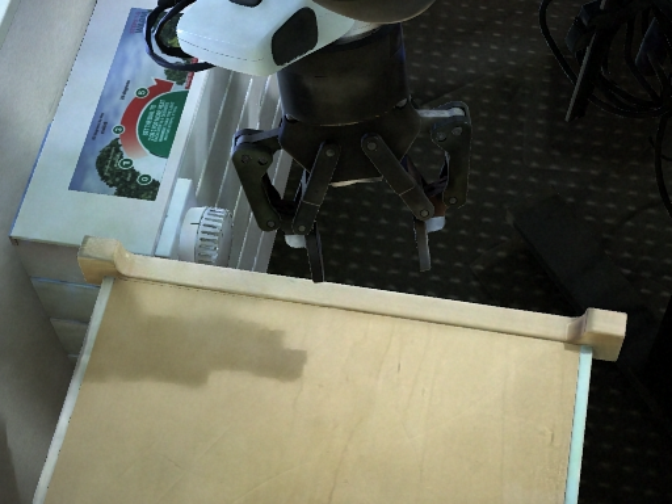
Q: hey which is further back, point (11, 340) or point (505, 87)
Reply in plain English.
A: That's point (505, 87).
Q: how far away is point (68, 403) from the camera in this shot
Reply in plain English.
A: That's 0.905 metres.
Q: Point (122, 172) — depth? Reply in plain English.
A: I'd estimate 1.107 metres.
Q: What is the distance between the camera and point (664, 151)? Reply in plain English.
A: Approximately 1.820 metres.
